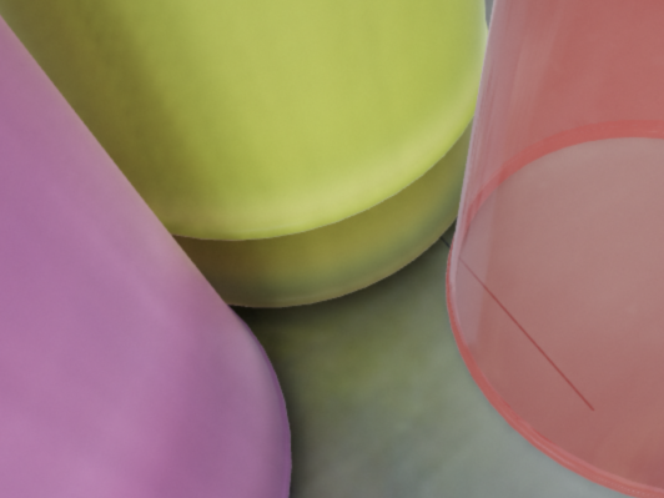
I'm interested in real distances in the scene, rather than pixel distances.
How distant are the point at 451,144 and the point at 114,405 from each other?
6.7 cm

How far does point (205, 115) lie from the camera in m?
0.088

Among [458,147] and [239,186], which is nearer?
[239,186]

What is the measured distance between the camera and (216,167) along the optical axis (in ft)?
0.313

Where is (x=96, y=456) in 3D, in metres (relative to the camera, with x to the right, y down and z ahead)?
(-0.021, 0.018, 0.064)

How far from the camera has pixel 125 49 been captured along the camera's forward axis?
0.265ft

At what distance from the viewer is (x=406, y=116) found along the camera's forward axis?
0.099 meters

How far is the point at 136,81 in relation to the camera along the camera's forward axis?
0.277 feet

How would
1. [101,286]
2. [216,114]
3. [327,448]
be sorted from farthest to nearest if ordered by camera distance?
[327,448]
[216,114]
[101,286]

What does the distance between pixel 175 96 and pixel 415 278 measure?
5.7 cm

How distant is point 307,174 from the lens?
0.322ft

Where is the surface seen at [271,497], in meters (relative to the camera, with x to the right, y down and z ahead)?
(-0.009, 0.036, 0.101)

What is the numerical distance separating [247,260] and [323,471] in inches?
1.40

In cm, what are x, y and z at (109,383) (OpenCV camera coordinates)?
(-2.0, 1.2, 6.4)

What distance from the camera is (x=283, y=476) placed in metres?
0.106

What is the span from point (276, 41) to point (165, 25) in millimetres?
13

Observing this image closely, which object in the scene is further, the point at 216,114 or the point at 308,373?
the point at 308,373

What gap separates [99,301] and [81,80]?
1.47 inches

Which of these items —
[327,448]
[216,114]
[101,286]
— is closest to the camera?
[101,286]

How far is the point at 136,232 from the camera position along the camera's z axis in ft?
0.240

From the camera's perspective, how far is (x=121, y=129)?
9.3 cm
